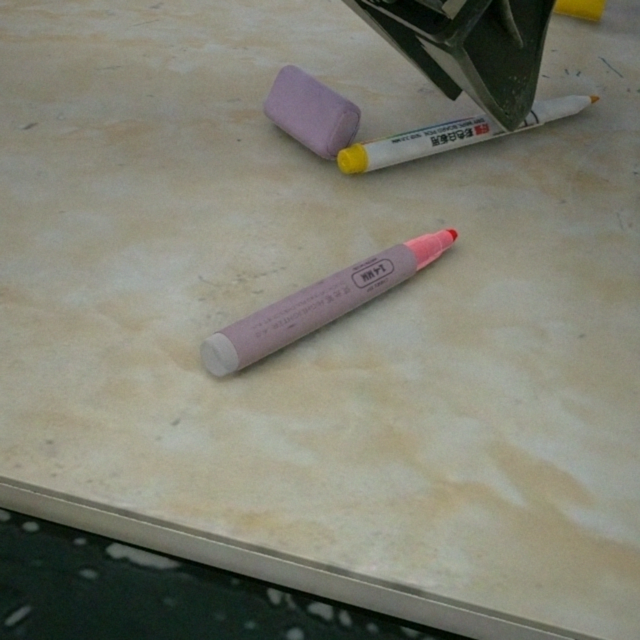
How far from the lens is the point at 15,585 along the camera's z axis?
0.662 ft

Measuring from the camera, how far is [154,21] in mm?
466

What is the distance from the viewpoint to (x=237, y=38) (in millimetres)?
455

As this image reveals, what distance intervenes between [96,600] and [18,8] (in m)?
0.36

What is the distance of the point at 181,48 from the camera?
441mm

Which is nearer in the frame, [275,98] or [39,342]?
[39,342]

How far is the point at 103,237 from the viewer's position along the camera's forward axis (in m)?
0.31

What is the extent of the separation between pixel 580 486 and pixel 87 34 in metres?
0.33

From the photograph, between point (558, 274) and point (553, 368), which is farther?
point (558, 274)

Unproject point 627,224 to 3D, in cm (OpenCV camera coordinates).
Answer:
(11.0, -3.4, 33.9)

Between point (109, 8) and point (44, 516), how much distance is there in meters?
0.32

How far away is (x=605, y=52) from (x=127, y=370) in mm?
326

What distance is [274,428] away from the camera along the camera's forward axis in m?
0.24

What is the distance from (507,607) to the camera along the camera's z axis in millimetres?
205

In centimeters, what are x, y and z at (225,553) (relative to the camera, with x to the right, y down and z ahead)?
(-2.2, 5.4, 21.9)

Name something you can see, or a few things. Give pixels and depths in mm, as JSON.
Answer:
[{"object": "purple pen cap", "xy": [302, 97], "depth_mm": 361}, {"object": "white pen", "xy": [443, 138], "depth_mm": 366}]

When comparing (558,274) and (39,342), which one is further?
(558,274)

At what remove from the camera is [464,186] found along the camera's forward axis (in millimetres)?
354
